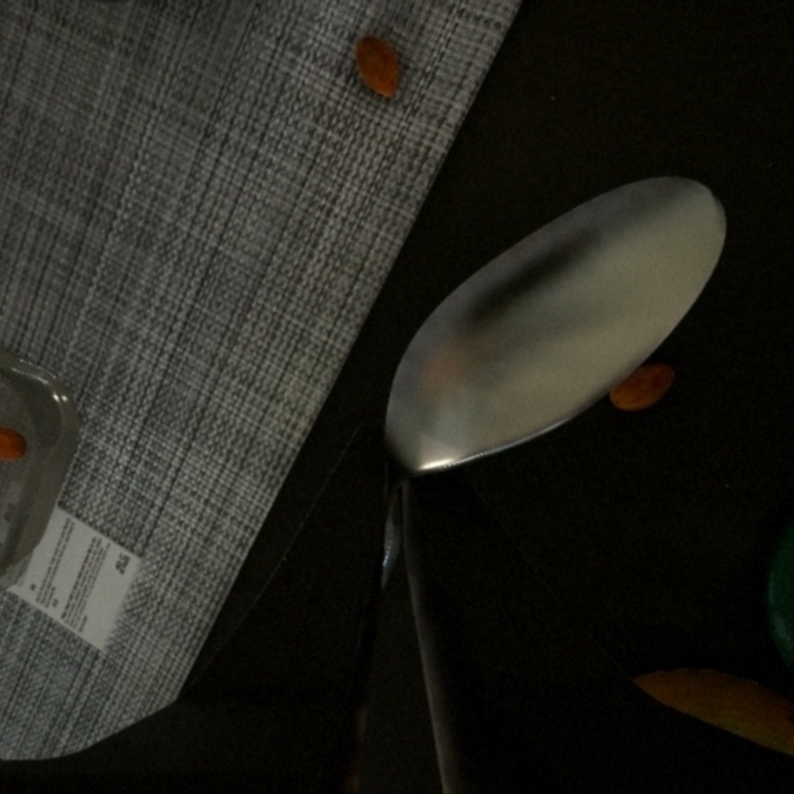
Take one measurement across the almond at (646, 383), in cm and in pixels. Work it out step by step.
True span ≈ 1.8 cm
Edges: (620, 407), (668, 365)
Span in pixels = √((668 − 620)² + (407 − 365)²) = 64 px
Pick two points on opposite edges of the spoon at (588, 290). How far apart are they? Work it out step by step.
True span ≈ 5.2 cm
Edges: (387, 468), (707, 187)
Span in pixels = √((707 − 387)² + (468 − 187)²) = 426 px
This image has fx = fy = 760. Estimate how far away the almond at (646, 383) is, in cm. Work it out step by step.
Depth = focal length × true span ÷ span in pixels = 760 × 1.8 ÷ 64 = 21.4 cm
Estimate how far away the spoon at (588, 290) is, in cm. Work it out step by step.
Depth = focal length × true span ÷ span in pixels = 760 × 5.2 ÷ 426 = 9.3 cm
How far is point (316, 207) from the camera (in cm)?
24.0
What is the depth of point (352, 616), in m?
0.084
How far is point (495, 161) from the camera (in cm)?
22.4
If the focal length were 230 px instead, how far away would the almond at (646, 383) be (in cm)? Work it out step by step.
Depth = focal length × true span ÷ span in pixels = 230 × 1.8 ÷ 64 = 6.5 cm
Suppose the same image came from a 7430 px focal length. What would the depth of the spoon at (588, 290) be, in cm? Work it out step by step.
Depth = focal length × true span ÷ span in pixels = 7430 × 5.2 ÷ 426 = 90.7 cm
